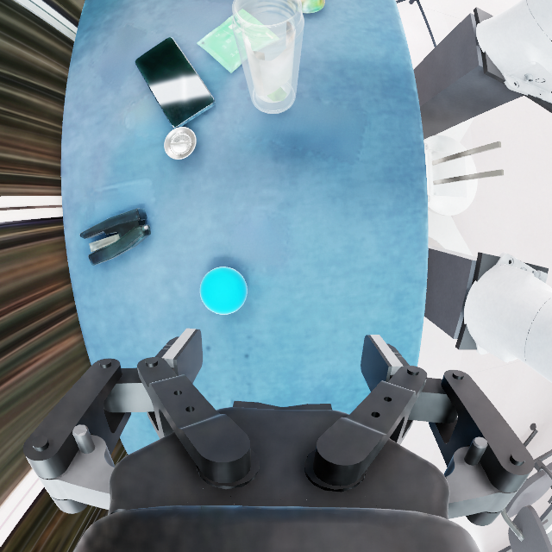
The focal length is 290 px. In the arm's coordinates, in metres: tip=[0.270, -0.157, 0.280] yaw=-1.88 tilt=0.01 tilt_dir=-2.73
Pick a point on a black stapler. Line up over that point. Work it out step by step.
Black stapler: pixel (137, 229)
Spot straight below the gripper: (281, 264)
Error right in the picture ≈ -0.203 m
Error up in the picture ≈ 0.048 m
Picture right, in the arm's axes = (cos(yaw), sin(yaw)) = (cos(-1.88), sin(-1.88)) = (-0.304, -0.953)
Picture up, in the arm's axes = (-sin(yaw), cos(yaw)) = (0.953, -0.304)
Move = error right * picture right + error up * picture up = -0.203 * (-0.304, -0.953) + 0.048 * (0.953, -0.304) = (0.107, 0.179) m
New position = tip + move = (0.270, -0.157) + (0.107, 0.179) = (0.377, 0.022) m
Length of the move = sqrt(0.107^2 + 0.179^2) = 0.209 m
Lined up already (within 0.02 m)? 0.209 >= 0.02, so no
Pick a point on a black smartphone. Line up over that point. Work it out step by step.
Black smartphone: pixel (171, 77)
Spot straight below the gripper: (281, 264)
Error right in the picture ≈ -0.172 m
Error up in the picture ≈ 0.281 m
Picture right, in the arm's axes = (cos(yaw), sin(yaw)) = (cos(-1.88), sin(-1.88)) = (-0.304, -0.953)
Picture up, in the arm's axes = (-sin(yaw), cos(yaw)) = (0.953, -0.304)
Move = error right * picture right + error up * picture up = -0.172 * (-0.304, -0.953) + 0.281 * (0.953, -0.304) = (0.320, 0.078) m
New position = tip + move = (0.270, -0.157) + (0.320, 0.078) = (0.590, -0.079) m
Length of the move = sqrt(0.320^2 + 0.078^2) = 0.329 m
Lined up already (within 0.02 m)? 0.329 >= 0.02, so no
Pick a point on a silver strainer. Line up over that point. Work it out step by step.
Silver strainer: pixel (183, 136)
Spot straight below the gripper: (281, 264)
Error right in the picture ≈ -0.138 m
Error up in the picture ≈ 0.176 m
Picture right, in the arm's axes = (cos(yaw), sin(yaw)) = (cos(-1.88), sin(-1.88)) = (-0.304, -0.953)
Picture up, in the arm's axes = (-sin(yaw), cos(yaw)) = (0.953, -0.304)
Move = error right * picture right + error up * picture up = -0.138 * (-0.304, -0.953) + 0.176 * (0.953, -0.304) = (0.210, 0.078) m
New position = tip + move = (0.270, -0.157) + (0.210, 0.078) = (0.480, -0.079) m
Length of the move = sqrt(0.210^2 + 0.078^2) = 0.224 m
Lined up already (within 0.02 m)? 0.224 >= 0.02, so no
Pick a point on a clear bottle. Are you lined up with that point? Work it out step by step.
Clear bottle: pixel (263, 29)
Spot straight below the gripper: (281, 264)
Error right in the picture ≈ -0.021 m
Error up in the picture ≈ 0.217 m
Picture right, in the arm's axes = (cos(yaw), sin(yaw)) = (cos(-1.88), sin(-1.88)) = (-0.304, -0.953)
Picture up, in the arm's axes = (-sin(yaw), cos(yaw)) = (0.953, -0.304)
Move = error right * picture right + error up * picture up = -0.021 * (-0.304, -0.953) + 0.217 * (0.953, -0.304) = (0.213, -0.046) m
New position = tip + move = (0.270, -0.157) + (0.213, -0.046) = (0.483, -0.203) m
Length of the move = sqrt(0.213^2 + (-0.046)^2) = 0.218 m
Lined up (within 0.02 m)? 0.218 >= 0.02, so no
